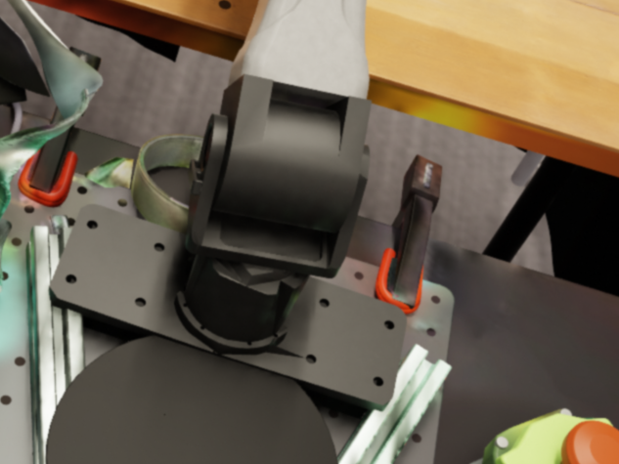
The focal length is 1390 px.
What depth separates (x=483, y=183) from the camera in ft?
7.033

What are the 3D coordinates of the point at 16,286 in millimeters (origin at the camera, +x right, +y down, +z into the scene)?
(-167, 31, 789)

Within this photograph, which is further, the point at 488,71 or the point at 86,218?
the point at 488,71

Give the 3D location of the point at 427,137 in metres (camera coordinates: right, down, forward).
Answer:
(0.184, -0.148, 2.168)

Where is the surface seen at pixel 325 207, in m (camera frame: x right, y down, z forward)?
(0.008, -0.012, 0.697)

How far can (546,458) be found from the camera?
76.0cm

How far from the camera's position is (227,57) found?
973 millimetres

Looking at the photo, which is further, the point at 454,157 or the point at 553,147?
the point at 454,157

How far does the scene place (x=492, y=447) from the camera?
0.776m

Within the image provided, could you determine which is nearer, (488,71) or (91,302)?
(91,302)

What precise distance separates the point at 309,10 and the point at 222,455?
0.773 feet

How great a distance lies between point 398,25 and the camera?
1.005 meters

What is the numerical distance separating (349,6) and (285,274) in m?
0.143

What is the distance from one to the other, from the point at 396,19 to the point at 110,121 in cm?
105.7

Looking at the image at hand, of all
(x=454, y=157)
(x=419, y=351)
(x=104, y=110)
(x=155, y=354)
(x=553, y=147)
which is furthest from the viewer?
(x=454, y=157)

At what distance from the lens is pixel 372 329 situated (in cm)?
80.0

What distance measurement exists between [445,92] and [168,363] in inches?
12.99

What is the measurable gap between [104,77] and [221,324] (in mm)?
1356

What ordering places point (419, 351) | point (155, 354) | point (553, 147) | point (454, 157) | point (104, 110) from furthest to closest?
1. point (454, 157)
2. point (104, 110)
3. point (553, 147)
4. point (419, 351)
5. point (155, 354)

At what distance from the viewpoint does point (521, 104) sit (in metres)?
0.993

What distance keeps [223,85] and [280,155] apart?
1.443 meters

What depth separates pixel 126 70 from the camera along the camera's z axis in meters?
2.072

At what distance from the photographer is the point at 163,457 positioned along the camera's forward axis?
28.33 inches
